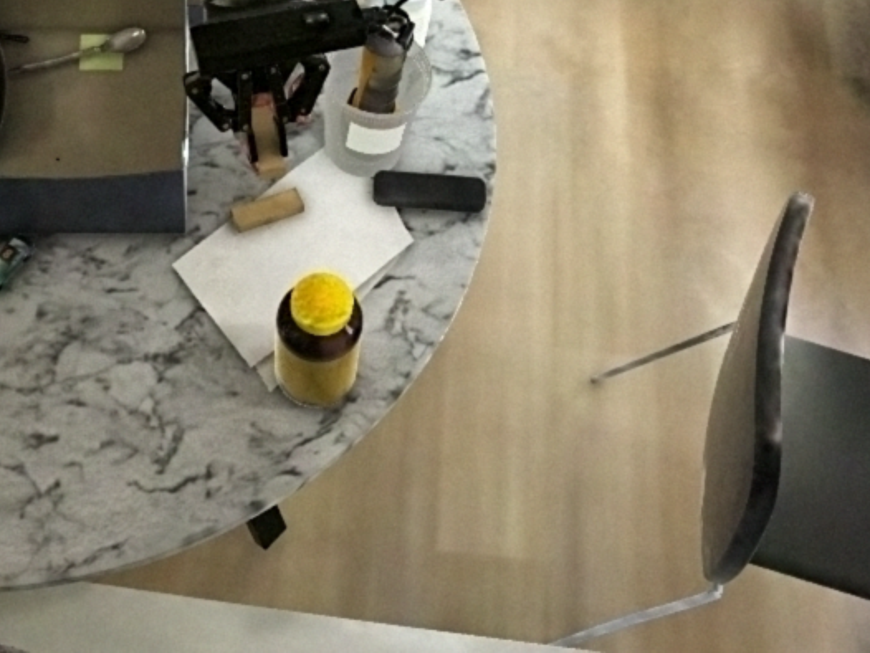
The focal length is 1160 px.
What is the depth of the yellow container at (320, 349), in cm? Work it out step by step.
Physical size ~ 7.8 cm
Edge pixels: (274, 344), (358, 353)
Size in pixels = sqrt((358 - 274)**2 + (353 - 344)**2) = 84 px
Depth = focal length * physical size / size in pixels = 1160 * 7.8 / 84 = 107.7 cm
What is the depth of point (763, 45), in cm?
243.9
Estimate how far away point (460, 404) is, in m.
1.98
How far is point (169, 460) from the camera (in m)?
1.12
